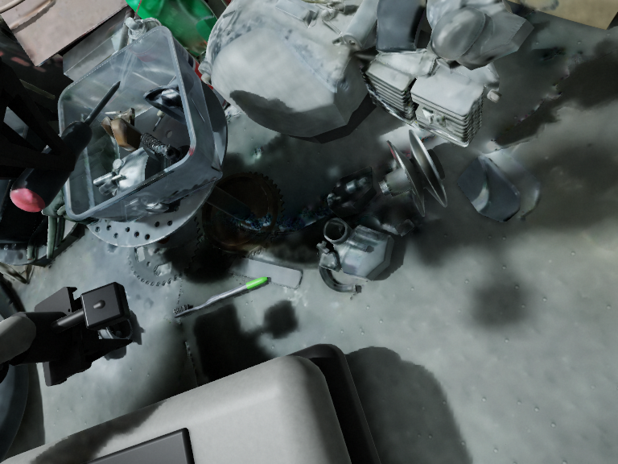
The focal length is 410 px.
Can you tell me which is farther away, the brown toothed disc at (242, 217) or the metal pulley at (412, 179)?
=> The brown toothed disc
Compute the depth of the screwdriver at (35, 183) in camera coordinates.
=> 28.9 cm
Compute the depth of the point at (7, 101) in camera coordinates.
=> 26.7 cm
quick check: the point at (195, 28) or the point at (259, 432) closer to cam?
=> The point at (259, 432)
